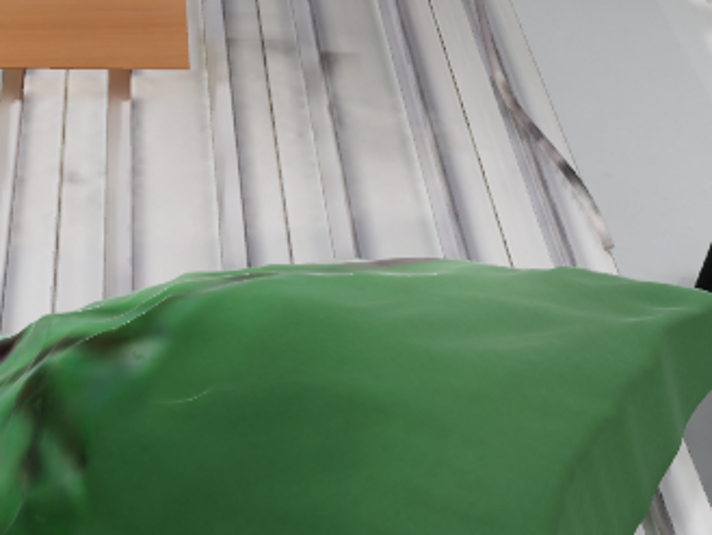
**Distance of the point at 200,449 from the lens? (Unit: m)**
The z-distance from the camera to the point at 200,449 is 0.328 metres.

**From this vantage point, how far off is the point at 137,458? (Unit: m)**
The point at 137,458 has a depth from the camera of 0.326 metres.

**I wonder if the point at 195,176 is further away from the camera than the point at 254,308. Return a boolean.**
True

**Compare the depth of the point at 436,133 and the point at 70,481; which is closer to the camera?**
Checking the point at 436,133 against the point at 70,481, the one with less depth is the point at 70,481.

